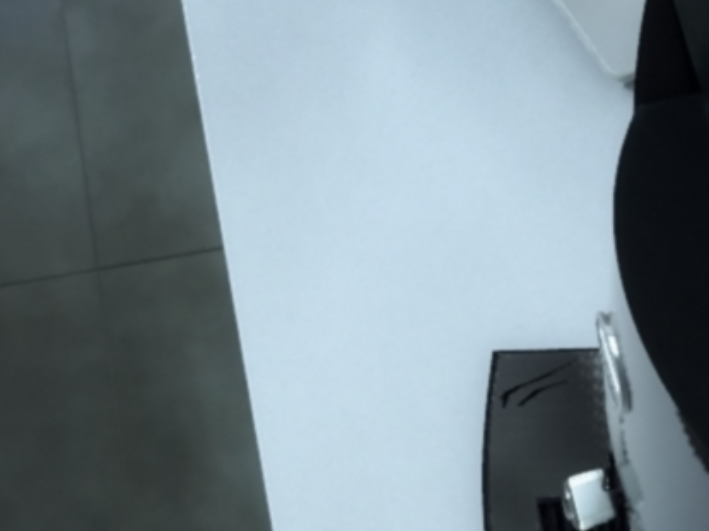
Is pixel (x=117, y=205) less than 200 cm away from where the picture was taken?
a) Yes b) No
b
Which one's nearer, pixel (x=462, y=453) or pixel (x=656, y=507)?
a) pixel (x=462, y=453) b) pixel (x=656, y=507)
b
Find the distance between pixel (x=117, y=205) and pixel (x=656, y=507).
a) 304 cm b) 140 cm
b
